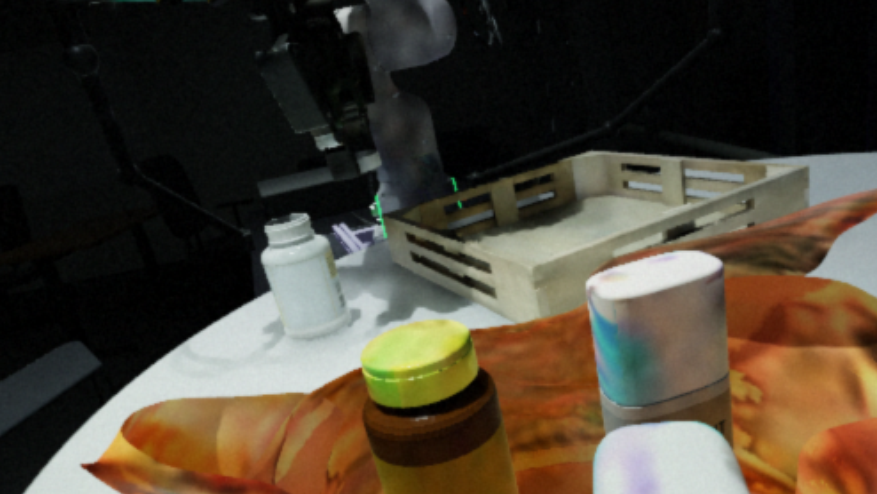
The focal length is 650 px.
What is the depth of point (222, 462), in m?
0.198
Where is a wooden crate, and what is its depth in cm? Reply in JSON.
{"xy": [506, 247], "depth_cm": 67.3}
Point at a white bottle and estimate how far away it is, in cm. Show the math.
Position in the image: (322, 302)
Edges: (283, 217), (323, 335)
Apparent size = √((323 − 283)² + (335 − 217)²) = 125 px
Actual size ≈ 10.5 cm
Distance from the camera = focal length × actual size ÷ apparent size = 650 × 10.5 ÷ 125 = 54.6 cm
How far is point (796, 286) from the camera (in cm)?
25.0
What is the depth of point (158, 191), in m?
1.160
